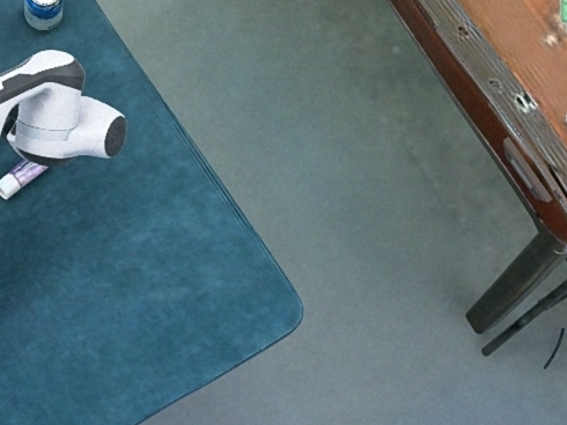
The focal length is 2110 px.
Tell me the distance from the viewpoint to point column 355, row 149. A rough figure will do. Spell it out. Answer: Four hundred fifty-seven centimetres.
Where along the depth axis is point column 90, row 211, counting from the camera? A rough figure will do. Spell it out. Answer: Three hundred sixty-four centimetres.
Which lies at the greater depth: point column 400, row 306 or point column 175, row 375? Answer: Point column 400, row 306.
